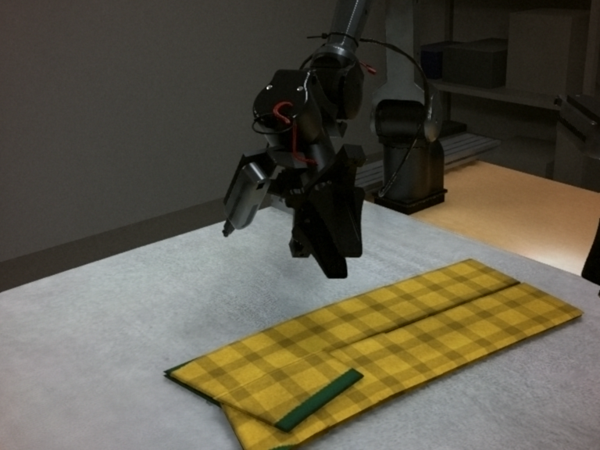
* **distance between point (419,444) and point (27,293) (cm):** 53.2
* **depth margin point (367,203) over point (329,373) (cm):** 45.8
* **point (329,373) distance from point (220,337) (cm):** 15.5
